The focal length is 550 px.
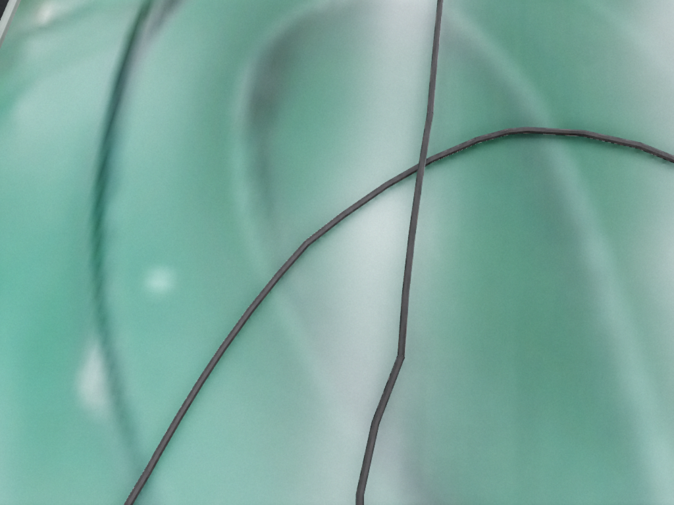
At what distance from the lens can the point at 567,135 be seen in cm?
29.7

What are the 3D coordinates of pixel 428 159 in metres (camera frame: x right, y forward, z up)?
(0.048, 0.290, 0.049)

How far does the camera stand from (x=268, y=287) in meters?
0.269

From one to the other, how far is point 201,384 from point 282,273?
0.064 metres

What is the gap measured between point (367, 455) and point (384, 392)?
2.8 centimetres

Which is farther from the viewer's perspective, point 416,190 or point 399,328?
point 416,190

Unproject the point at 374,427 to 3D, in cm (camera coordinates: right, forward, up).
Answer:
(1.7, 24.5, -7.7)

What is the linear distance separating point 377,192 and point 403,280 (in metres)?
0.049

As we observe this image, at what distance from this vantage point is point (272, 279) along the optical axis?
0.270m

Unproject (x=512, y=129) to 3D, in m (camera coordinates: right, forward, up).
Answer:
(0.094, 0.296, 0.066)

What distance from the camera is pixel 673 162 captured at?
28.9cm

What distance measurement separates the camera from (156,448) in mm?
244

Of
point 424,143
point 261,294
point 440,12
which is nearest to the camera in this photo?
point 261,294

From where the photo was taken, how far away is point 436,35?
12.43 inches

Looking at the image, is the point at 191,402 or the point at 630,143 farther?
the point at 630,143

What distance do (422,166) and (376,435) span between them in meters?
0.136

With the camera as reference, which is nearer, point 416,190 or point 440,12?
point 416,190

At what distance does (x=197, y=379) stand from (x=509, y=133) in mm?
203

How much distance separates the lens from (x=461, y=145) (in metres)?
0.293

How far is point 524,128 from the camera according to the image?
29.6 centimetres

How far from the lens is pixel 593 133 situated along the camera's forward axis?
29.4 cm

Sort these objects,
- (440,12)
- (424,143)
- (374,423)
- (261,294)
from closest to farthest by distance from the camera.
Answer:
(374,423) → (261,294) → (424,143) → (440,12)

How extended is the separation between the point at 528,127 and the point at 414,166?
66 mm
